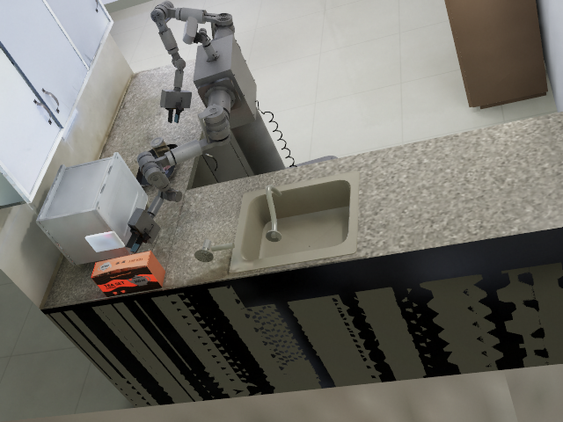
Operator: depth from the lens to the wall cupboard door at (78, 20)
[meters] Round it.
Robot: 3.2
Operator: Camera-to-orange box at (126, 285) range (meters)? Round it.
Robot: 3.0
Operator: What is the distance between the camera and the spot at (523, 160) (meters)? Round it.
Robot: 2.8
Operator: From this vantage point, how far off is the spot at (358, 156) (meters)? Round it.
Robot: 3.2
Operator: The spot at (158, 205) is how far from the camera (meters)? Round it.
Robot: 3.2
